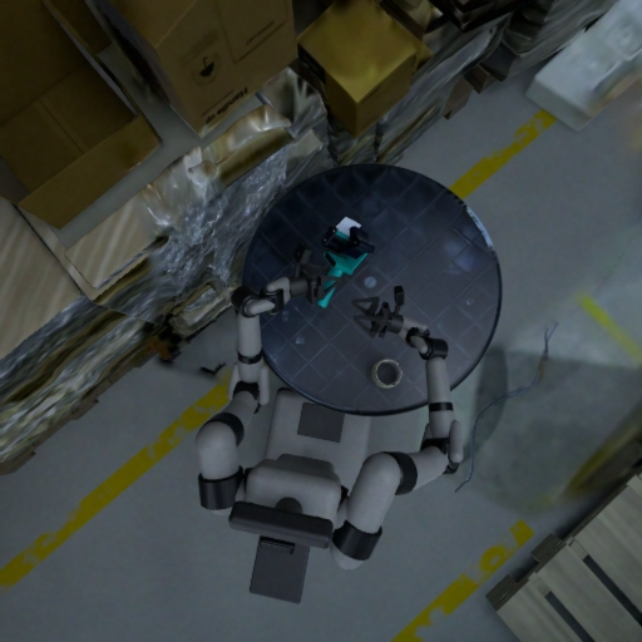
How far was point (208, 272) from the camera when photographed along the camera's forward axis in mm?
1603

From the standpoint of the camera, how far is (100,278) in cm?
126.3

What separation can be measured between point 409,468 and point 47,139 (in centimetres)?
147.9

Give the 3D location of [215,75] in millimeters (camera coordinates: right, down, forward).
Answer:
(-299, -692, 1171)

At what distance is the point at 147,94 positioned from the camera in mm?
1366

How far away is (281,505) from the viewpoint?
77.6 cm

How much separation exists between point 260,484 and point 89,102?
1334mm

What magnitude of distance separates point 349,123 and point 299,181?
27.2 centimetres

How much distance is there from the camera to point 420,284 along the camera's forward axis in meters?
1.48

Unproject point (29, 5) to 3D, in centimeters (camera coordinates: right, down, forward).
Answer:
(-81.7, -88.4, 116.3)

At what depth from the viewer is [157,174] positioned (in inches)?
51.93

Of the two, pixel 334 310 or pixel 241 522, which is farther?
pixel 334 310

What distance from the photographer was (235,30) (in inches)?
43.54

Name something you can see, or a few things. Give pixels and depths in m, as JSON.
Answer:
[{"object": "teal black tape dispenser", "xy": [354, 250], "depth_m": 1.060}]

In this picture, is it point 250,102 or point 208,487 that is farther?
point 250,102

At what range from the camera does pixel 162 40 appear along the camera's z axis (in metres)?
0.98

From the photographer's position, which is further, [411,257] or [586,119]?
[586,119]

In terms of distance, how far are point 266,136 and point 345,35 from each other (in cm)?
40.9
